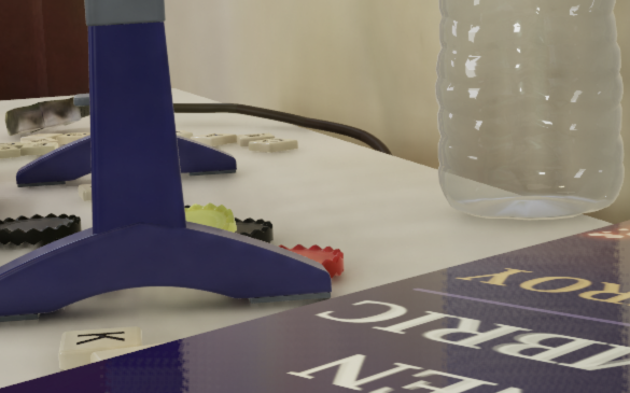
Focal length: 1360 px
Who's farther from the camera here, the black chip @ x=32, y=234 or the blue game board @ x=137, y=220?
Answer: The farther one is the black chip.
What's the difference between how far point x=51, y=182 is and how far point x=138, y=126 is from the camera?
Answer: 258 millimeters farther.
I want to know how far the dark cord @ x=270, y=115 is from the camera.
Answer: Its depth is about 825 millimeters.
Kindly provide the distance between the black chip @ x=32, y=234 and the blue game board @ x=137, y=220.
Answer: 118 millimeters
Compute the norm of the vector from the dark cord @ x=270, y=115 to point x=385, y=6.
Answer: Roughly 121 millimeters in a straight line.
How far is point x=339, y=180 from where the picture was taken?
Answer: Depth: 590 millimeters.
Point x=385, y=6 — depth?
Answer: The depth is 889 millimeters.
